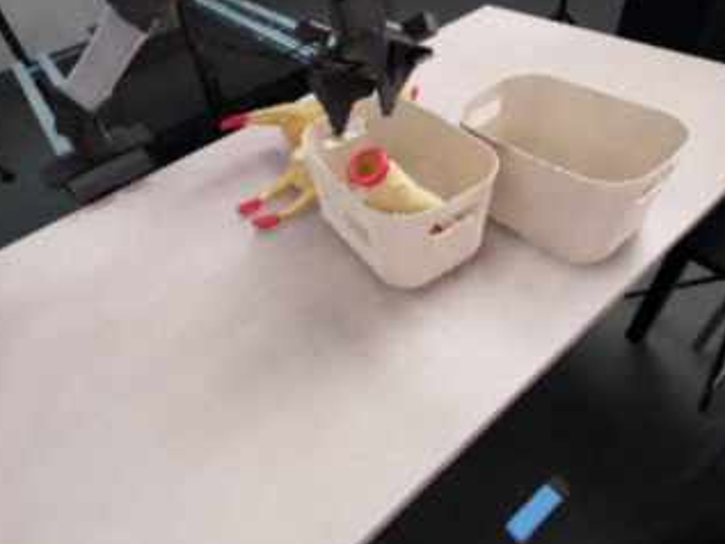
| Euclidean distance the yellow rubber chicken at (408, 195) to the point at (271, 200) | 33.2 centimetres |
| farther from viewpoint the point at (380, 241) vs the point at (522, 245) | The point at (522, 245) |
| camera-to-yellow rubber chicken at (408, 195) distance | 51.8 centimetres |
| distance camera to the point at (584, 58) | 98.9 centimetres |
